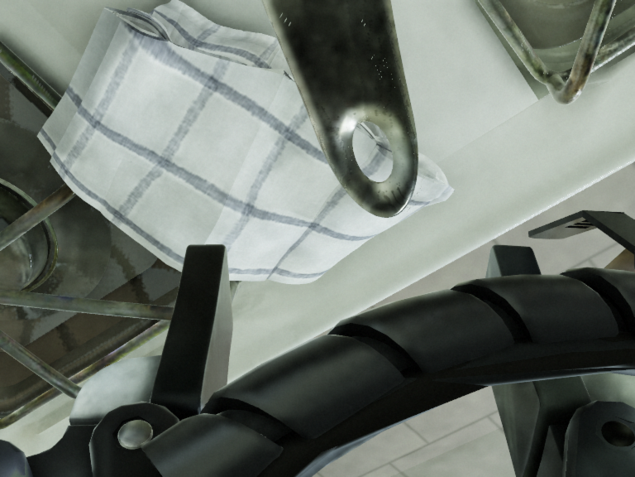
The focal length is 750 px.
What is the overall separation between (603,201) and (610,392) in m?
1.48

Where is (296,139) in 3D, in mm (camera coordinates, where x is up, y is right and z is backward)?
(41, -9, -307)

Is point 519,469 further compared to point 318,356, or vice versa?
point 519,469

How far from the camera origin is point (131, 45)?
0.889ft

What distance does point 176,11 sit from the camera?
11.86 inches

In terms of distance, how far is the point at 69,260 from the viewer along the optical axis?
426mm

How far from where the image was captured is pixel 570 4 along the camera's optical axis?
0.33 m

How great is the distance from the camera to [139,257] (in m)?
0.43

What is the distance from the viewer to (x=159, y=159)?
0.979 ft

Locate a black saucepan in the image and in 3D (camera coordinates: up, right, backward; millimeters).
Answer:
[370, 79], at (34, 12, -162)

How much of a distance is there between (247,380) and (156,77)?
0.23 metres

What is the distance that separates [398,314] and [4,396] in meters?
0.47

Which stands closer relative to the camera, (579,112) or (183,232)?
(183,232)

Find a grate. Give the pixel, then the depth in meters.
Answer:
(59, 382), 0.404 meters

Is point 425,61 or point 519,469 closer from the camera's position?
point 519,469

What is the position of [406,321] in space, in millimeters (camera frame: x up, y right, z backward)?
(-8, 9, -73)

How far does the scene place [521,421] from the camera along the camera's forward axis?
115 millimetres

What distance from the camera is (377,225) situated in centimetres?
33.9

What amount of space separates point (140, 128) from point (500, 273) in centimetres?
19.8
